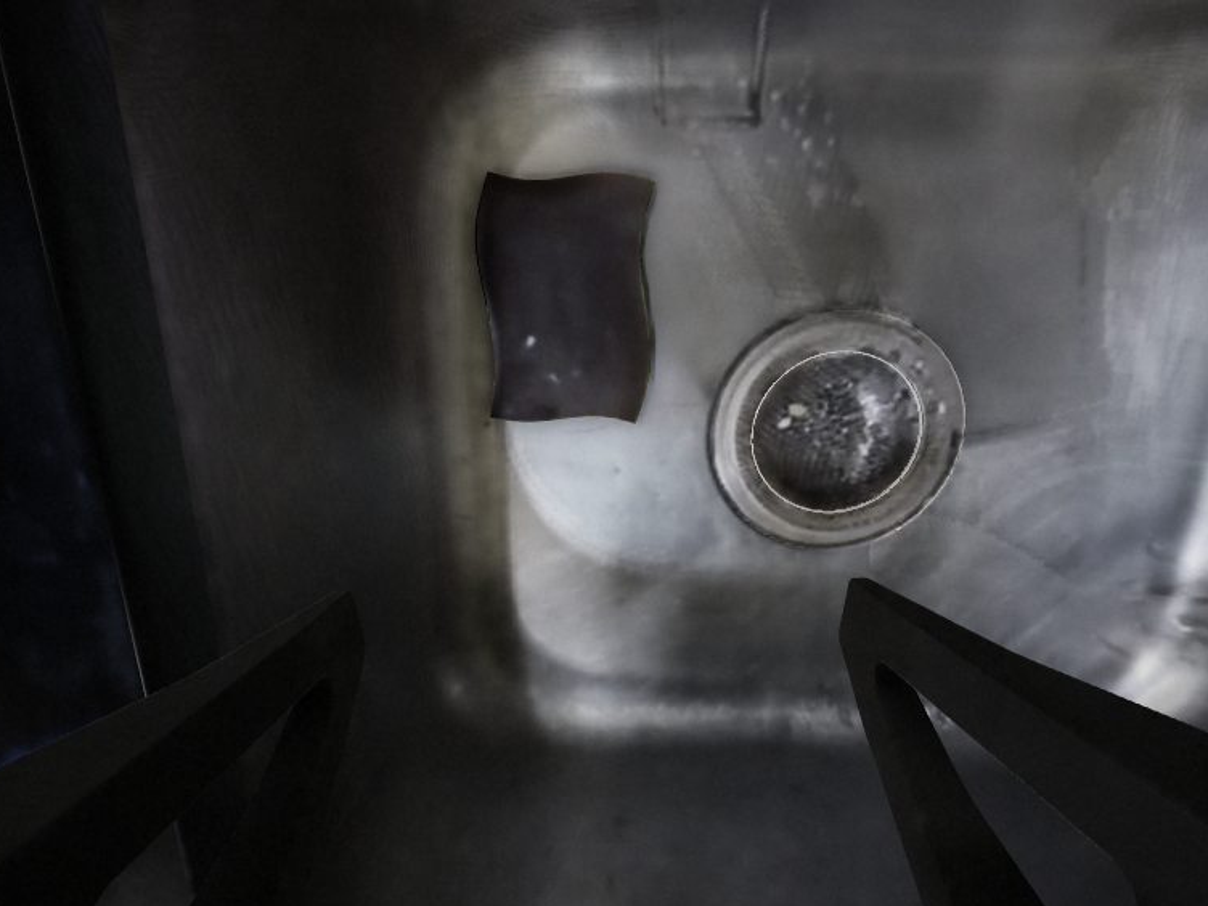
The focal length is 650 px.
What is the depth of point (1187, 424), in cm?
29.9
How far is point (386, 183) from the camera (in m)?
0.235
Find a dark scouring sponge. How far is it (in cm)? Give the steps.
Pixel: (553, 341)
Edges: (562, 419), (565, 176)
Size in pixels = sqrt((565 - 562)^2 + (419 - 176)^2) = 243 px
Physical size ≈ 10.3 cm
Distance = focal length * physical size / size in pixels = 650 * 10.3 / 243 = 27.6 cm
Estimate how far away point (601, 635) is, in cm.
34.1
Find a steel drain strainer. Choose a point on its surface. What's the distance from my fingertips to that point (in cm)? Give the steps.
Where the fingertips would meet: at (601, 612), depth ≈ 11.7 cm
Steel drain strainer: at (794, 412), depth ≈ 32.7 cm
Forward = object depth - fingertip depth = 32.7 - 11.7 = 21.0 cm
Right of the fingertips ≈ 9.9 cm
Down from the fingertips ≈ -5.2 cm
Distance = sqrt(forward^2 + right^2 + down^2) = sqrt(21.0^2 + 9.9^2 + (-5.2)^2) = 23.8 cm
